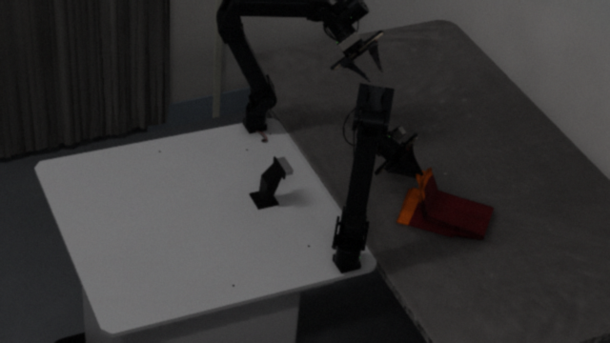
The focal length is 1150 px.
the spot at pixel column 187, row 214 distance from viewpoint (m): 2.98
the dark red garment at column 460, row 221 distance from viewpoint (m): 3.03
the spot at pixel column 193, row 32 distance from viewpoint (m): 4.30
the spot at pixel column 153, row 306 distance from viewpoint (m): 2.72
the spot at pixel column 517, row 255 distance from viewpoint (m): 2.97
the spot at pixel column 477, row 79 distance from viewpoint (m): 3.59
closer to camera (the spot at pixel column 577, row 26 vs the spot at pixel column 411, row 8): spot at pixel column 577, row 26
